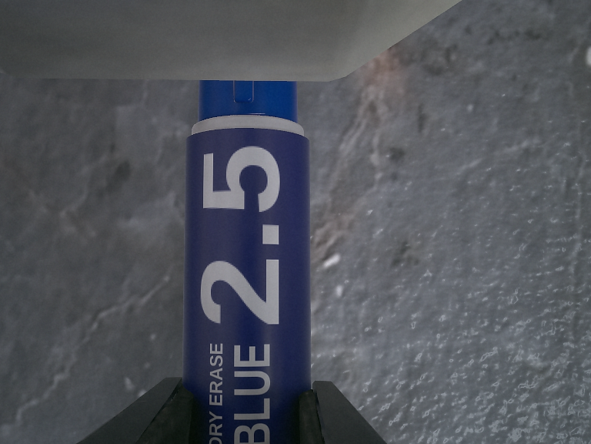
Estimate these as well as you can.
Prompt: Give me the depth of the spot at pixel x=2, y=267.
Response: 17.3 cm.

Prompt: In the actual world, the spot at pixel x=2, y=267 is how far from the spot at pixel x=462, y=358?
Response: Around 11.3 cm, point to point.

Prompt: Which one is closer up, the spot at pixel x=304, y=261 or the spot at pixel x=462, y=358?
Response: the spot at pixel x=304, y=261

Prompt: Quick one: depth of the spot at pixel x=447, y=63?
Response: 18.3 cm from the camera.

Prompt: Which of the two, the spot at pixel x=278, y=351 or the spot at pixel x=369, y=224, is further from the camera?
Response: The spot at pixel x=369, y=224, by depth.

Prompt: i need the depth for the spot at pixel x=123, y=82
Response: That's 17.8 cm.

